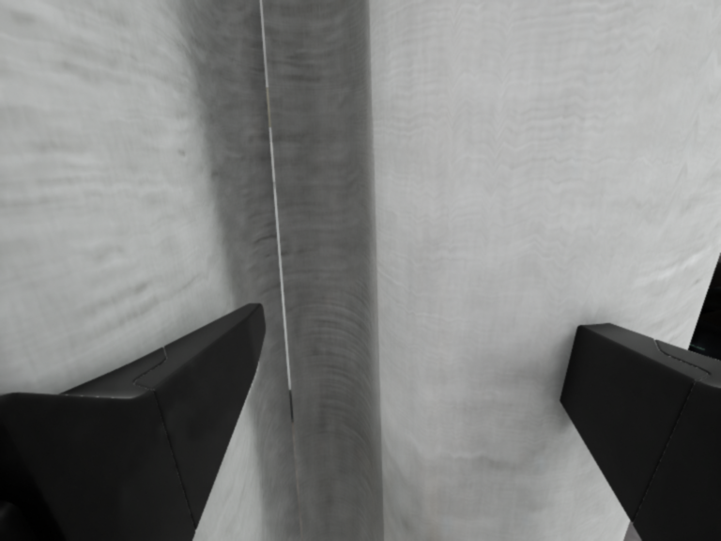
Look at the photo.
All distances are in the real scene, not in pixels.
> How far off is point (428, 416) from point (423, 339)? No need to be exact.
My estimate is 0.03 meters.
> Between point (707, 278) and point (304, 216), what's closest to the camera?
Pretty sure it's point (707, 278).
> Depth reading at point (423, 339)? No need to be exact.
Estimated at 0.10 meters.
